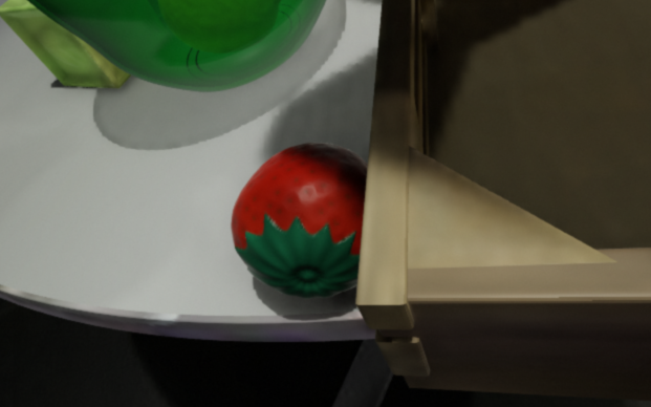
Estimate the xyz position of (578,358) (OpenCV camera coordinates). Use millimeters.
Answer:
(48, 29, 84)

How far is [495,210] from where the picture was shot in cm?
7.9

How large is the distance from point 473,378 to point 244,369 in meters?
0.904

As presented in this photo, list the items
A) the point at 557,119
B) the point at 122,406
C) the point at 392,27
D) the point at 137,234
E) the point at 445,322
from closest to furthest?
the point at 445,322 < the point at 392,27 < the point at 557,119 < the point at 137,234 < the point at 122,406

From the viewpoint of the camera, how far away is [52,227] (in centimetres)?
20.0

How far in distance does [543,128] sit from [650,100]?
0.109 feet

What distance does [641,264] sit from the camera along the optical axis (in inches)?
2.61

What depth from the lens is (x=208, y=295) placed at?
153 millimetres

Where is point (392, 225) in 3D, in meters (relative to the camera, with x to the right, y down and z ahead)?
(0.012, 0.004, 0.082)

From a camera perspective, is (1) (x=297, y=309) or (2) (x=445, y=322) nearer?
(2) (x=445, y=322)

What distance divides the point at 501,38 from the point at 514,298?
146 millimetres

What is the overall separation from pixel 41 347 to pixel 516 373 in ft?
4.332

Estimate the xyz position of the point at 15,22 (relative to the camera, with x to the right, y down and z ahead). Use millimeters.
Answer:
(-176, -103, 249)

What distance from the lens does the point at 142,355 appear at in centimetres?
102.2

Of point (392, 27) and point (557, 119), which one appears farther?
point (557, 119)

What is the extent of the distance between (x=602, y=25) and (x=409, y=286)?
15.5cm

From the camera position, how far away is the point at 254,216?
0.114 m

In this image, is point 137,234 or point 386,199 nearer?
point 386,199

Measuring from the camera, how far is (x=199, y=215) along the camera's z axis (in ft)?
0.583

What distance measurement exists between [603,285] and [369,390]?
82.0cm

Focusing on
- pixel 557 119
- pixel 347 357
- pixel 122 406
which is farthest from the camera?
pixel 122 406

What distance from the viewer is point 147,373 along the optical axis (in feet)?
3.241

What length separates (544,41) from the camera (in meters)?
0.173
